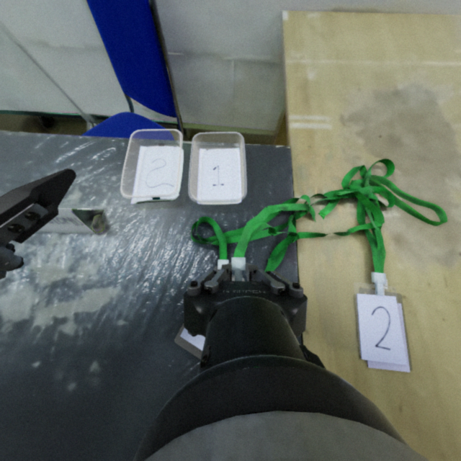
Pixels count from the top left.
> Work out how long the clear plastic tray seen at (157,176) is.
Looks like 16.9 cm.
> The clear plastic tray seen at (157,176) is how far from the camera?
About 34.6 cm.
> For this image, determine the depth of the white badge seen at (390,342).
Around 25.5 cm.
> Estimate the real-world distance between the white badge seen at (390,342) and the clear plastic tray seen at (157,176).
Close to 54.7 cm.
